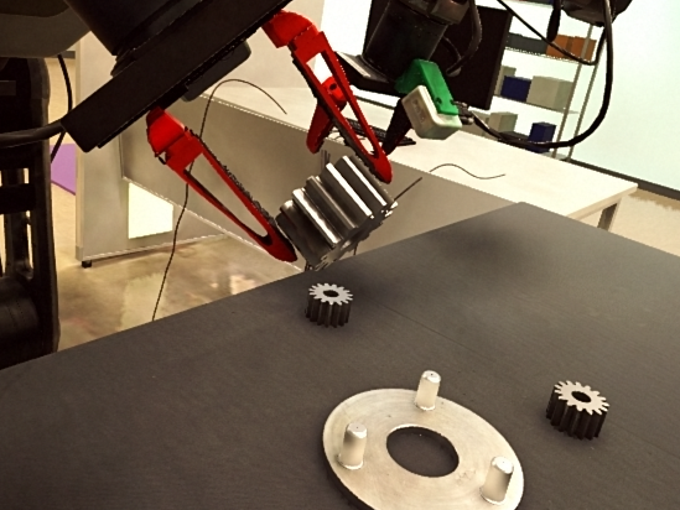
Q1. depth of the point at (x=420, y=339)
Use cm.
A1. 59.1

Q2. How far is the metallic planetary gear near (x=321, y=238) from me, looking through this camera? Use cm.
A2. 23.6

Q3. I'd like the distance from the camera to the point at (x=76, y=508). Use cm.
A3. 35.4

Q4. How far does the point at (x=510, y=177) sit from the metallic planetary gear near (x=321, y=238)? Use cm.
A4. 174.2

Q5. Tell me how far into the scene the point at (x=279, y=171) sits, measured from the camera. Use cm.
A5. 182.7

